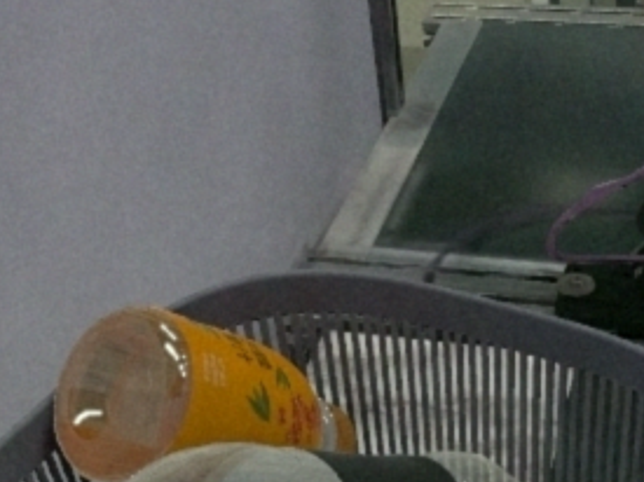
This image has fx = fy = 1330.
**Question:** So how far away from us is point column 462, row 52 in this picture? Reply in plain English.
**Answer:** 134.9 cm or so.

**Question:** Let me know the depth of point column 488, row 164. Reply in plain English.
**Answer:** 116.4 cm from the camera.

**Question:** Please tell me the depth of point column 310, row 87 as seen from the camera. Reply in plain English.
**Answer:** Approximately 106.8 cm.

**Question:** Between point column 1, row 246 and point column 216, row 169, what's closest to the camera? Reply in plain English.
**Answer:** Point column 1, row 246 is the nearer one.

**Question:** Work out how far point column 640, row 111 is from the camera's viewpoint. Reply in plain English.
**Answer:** 121.6 cm, roughly.

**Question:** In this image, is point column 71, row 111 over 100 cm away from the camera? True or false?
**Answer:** false

